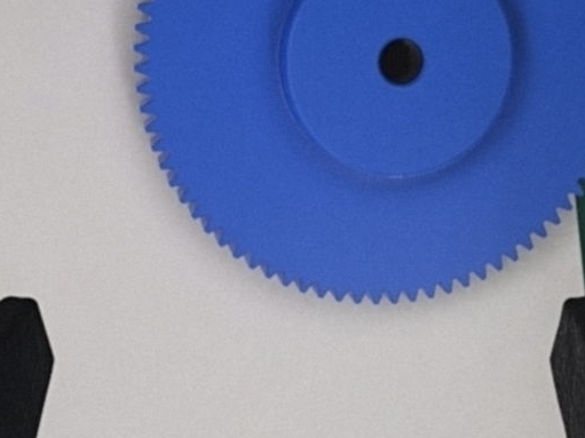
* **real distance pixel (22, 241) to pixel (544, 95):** 13.3 centimetres
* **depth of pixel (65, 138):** 26.1 centimetres
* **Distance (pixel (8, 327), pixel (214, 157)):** 13.8 centimetres
